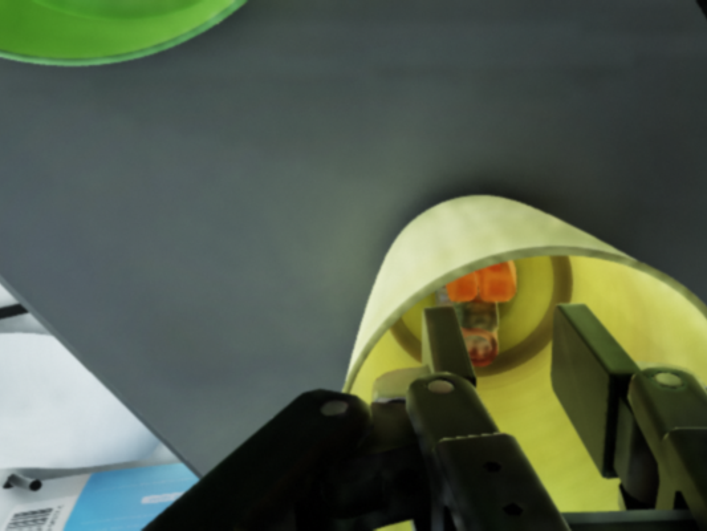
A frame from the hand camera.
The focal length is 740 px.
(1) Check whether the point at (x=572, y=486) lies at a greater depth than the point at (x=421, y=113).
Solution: no
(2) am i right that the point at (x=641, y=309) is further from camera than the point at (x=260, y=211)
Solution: no
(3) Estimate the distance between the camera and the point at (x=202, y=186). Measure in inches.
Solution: around 8 inches
